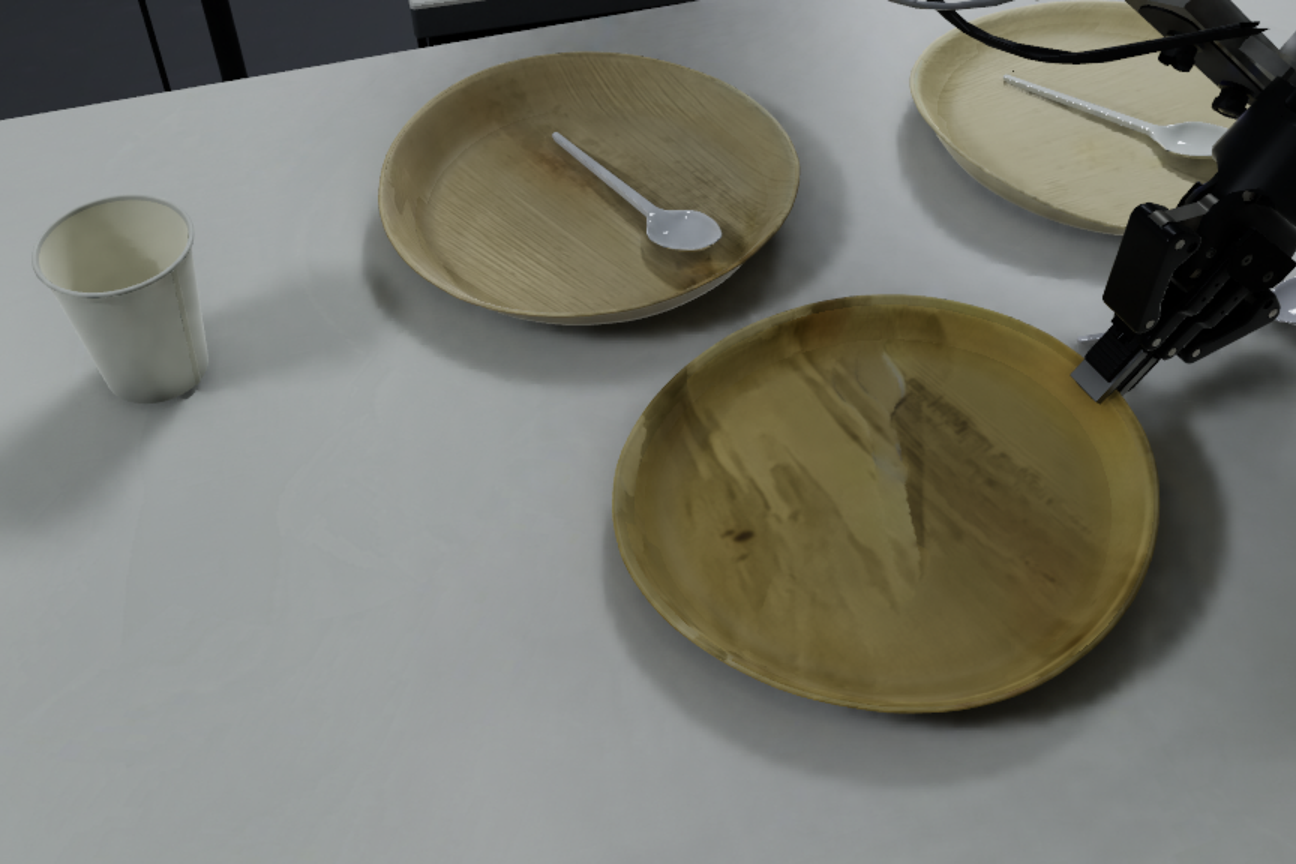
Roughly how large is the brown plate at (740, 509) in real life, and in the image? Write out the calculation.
Real span ≈ 25.9 cm
Opposite edges: (619, 457), (1154, 546)
Span in the image = √((1154 - 619)² + (546 - 457)²) = 542 px
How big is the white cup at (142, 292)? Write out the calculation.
Real span ≈ 10.9 cm
Opposite edges: (84, 202), (200, 380)
Span in the image = √((200 - 84)² + (380 - 202)²) = 212 px
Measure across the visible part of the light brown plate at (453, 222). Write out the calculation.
Real span ≈ 24.7 cm
Opposite edges: (378, 188), (798, 188)
Span in the image = 798 - 378 = 420 px
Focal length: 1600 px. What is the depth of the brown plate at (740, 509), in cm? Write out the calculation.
Distance from the camera = focal length × real span / span in the image = 1600 × 25.9 / 542 = 76.5 cm
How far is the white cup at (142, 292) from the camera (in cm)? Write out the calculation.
Distance from the camera = focal length × real span / span in the image = 1600 × 10.9 / 212 = 82.3 cm
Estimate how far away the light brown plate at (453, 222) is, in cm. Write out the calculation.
Distance from the camera = focal length × real span / span in the image = 1600 × 24.7 / 420 = 94.1 cm
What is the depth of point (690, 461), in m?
0.809
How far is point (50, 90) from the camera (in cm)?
238.1
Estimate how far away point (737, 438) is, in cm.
81.7
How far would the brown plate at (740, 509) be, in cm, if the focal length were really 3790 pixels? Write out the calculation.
Distance from the camera = focal length × real span / span in the image = 3790 × 25.9 / 542 = 181.1 cm
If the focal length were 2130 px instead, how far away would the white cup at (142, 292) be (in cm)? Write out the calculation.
Distance from the camera = focal length × real span / span in the image = 2130 × 10.9 / 212 = 109.5 cm
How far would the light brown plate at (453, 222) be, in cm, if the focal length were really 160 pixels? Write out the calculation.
Distance from the camera = focal length × real span / span in the image = 160 × 24.7 / 420 = 9.4 cm
